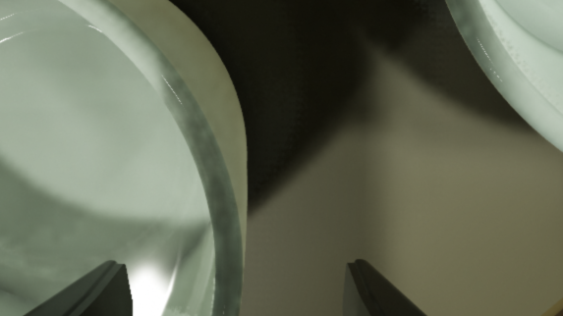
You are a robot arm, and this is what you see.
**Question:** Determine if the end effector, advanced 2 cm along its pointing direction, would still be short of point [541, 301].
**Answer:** yep

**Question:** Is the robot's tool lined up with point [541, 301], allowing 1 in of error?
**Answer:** nope

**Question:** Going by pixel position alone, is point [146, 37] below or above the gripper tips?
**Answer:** In the picture, point [146, 37] is above the gripper tips.

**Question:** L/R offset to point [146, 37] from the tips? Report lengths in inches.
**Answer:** My estimate is 0.4 in left.

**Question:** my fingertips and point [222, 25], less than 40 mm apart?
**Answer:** nope

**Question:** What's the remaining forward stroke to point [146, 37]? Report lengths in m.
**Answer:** 0.015 m.

